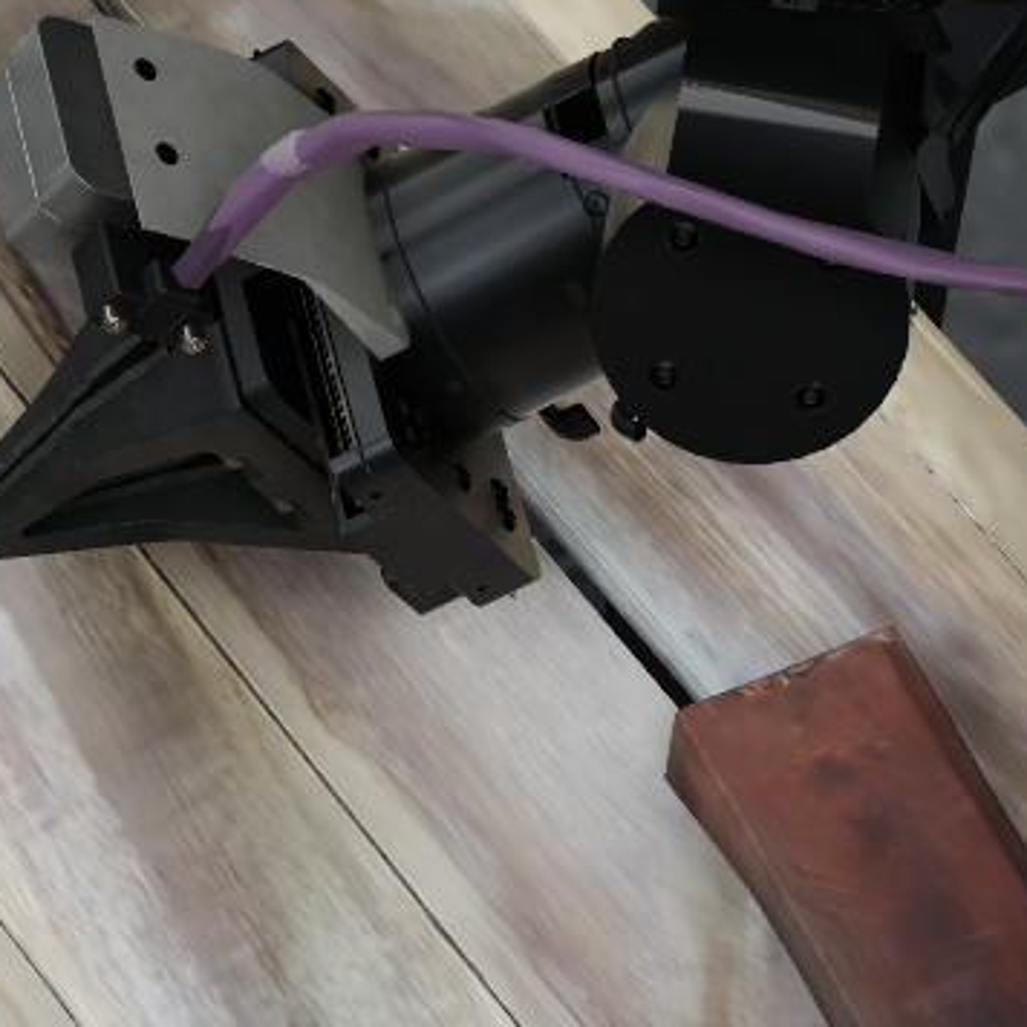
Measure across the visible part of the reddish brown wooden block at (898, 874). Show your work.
Actual size ≈ 5.0 cm
Edge pixels: (782, 946), (1003, 810)
Size in pixels = √((1003 - 782)² + (946 - 810)²) = 259 px
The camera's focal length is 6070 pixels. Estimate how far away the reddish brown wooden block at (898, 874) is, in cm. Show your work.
Distance = focal length × actual size / size in pixels = 6070 × 5.0 / 259 = 117.2 cm
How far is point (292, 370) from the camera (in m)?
1.162
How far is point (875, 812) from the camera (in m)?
1.177
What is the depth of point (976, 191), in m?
2.792
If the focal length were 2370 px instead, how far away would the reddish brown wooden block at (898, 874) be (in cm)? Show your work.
Distance = focal length × actual size / size in pixels = 2370 × 5.0 / 259 = 45.8 cm
